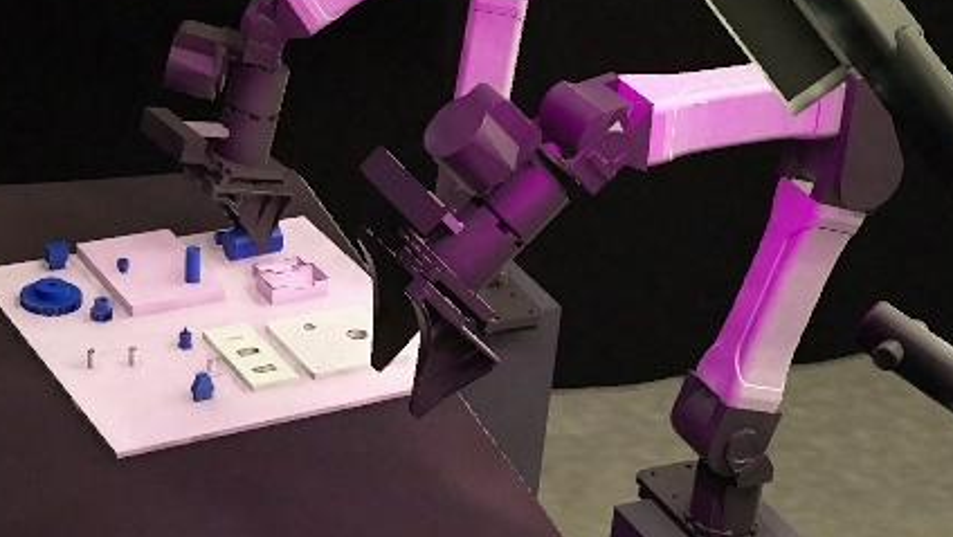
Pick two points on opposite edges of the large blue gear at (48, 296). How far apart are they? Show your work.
True span ≈ 6.2 cm
Opposite edges: (20, 296), (82, 296)
Span in the image = 82 - 20 = 62 px
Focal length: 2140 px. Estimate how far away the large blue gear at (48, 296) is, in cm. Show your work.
Depth = focal length * true span / span in the image = 2140 * 6.2 / 62 = 214.0 cm
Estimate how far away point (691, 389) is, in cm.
187.0
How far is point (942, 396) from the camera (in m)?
1.300
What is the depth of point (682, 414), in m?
1.874
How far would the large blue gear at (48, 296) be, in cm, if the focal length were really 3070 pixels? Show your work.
Depth = focal length * true span / span in the image = 3070 * 6.2 / 62 = 307.0 cm
